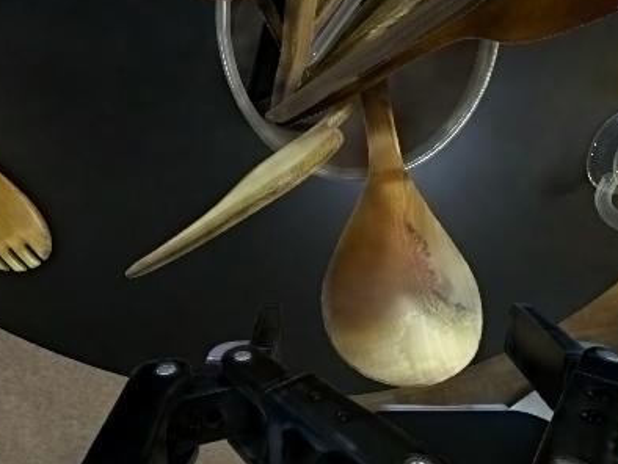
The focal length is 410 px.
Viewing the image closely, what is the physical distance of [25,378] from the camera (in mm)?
1205

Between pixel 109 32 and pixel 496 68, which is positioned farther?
pixel 496 68

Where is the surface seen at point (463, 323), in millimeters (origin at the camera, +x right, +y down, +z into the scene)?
(64, 38, 162)

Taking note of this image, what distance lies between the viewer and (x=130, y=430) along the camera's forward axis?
3.17 inches

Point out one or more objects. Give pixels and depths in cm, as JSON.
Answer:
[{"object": "wooden fork", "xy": [13, 224], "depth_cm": 34.0}]

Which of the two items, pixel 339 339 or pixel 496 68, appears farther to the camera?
pixel 496 68

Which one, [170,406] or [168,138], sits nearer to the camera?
[170,406]

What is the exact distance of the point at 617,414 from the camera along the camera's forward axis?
7.6 centimetres

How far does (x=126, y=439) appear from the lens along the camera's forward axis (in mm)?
78

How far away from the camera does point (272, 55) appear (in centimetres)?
29.2

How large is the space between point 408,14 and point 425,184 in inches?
8.21

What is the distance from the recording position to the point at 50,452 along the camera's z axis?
1309mm

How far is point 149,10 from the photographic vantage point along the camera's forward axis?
1.058 feet

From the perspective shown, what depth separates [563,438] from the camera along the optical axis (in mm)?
70

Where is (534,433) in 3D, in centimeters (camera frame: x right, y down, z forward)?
(4.7, 4.2, 8.0)

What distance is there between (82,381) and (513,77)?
1.366 m

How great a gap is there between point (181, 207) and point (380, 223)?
23.3 centimetres

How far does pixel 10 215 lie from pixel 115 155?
0.303ft
